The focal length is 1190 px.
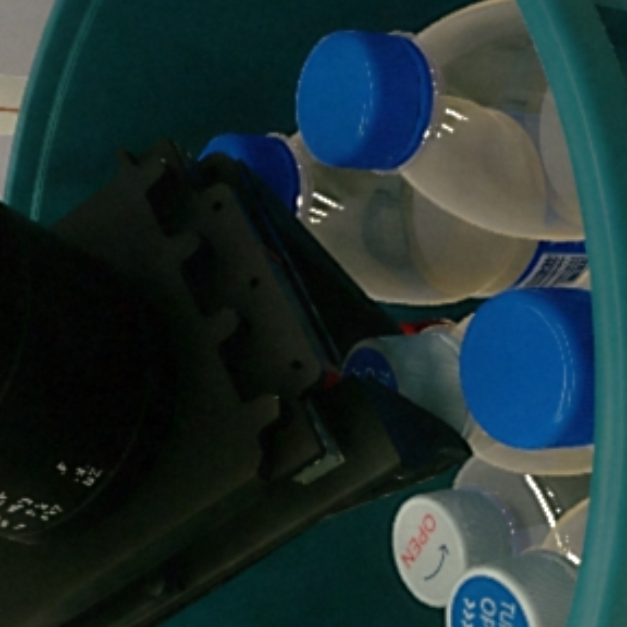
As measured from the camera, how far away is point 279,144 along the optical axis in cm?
31.8

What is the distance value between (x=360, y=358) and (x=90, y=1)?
0.407ft

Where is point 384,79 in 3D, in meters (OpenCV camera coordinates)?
(0.015, -0.050, 0.256)

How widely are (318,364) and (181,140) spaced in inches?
6.74

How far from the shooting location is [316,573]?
0.388 meters

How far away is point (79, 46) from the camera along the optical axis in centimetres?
33.2

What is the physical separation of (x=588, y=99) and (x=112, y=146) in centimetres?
21.3

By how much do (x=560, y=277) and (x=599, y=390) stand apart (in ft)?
0.660

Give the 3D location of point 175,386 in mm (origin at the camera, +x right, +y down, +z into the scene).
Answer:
(-26, 14, 222)

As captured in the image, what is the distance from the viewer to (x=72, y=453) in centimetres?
19.9

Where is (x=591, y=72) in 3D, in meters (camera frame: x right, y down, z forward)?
(0.039, -0.035, 0.176)

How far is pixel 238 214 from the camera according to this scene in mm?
235

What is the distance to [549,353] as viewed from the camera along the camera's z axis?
0.217 meters

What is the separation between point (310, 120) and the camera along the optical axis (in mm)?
273

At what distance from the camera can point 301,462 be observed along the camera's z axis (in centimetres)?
21.3

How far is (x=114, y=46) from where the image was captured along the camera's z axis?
1.105 ft
